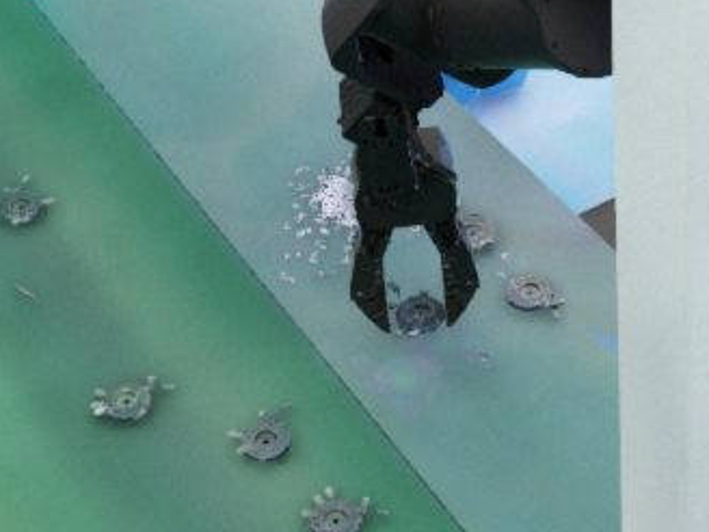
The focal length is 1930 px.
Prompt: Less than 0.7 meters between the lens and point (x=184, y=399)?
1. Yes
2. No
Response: 2

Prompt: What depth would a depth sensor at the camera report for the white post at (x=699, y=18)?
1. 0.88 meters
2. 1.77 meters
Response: 1

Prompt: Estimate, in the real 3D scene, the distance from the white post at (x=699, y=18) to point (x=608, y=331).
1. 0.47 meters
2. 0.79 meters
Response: 2

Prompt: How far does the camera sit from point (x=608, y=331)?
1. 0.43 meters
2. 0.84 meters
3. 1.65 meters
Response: 3

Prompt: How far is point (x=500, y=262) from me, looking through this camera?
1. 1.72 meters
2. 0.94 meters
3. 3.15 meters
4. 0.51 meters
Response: 1

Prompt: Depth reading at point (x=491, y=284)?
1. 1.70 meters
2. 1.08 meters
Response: 1

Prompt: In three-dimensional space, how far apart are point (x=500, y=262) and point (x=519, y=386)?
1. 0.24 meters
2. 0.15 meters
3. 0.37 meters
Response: 2

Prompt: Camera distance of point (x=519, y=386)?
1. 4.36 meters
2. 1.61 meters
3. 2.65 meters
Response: 2

